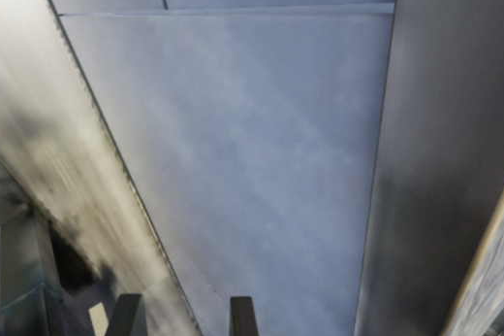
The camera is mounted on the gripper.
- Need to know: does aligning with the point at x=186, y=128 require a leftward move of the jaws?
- yes
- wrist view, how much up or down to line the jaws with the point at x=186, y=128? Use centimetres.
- 1.3 cm up
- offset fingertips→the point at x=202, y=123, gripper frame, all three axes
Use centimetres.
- 0.1 cm right, 2.5 cm up, 18.2 cm forward
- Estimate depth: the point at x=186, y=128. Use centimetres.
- 29.3 cm
